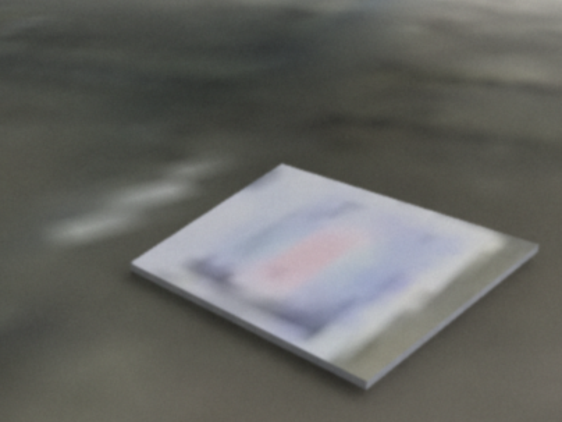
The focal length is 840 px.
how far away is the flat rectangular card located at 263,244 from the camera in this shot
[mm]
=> 148 millimetres
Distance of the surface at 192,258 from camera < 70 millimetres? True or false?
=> false
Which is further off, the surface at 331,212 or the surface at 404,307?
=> the surface at 331,212
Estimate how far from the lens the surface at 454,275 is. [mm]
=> 138 millimetres
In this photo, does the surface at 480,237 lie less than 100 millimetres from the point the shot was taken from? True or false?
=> false
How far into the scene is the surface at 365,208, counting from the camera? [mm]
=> 159 millimetres
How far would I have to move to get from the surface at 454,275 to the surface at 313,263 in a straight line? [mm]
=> 23 millimetres
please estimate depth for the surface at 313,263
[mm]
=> 142 millimetres
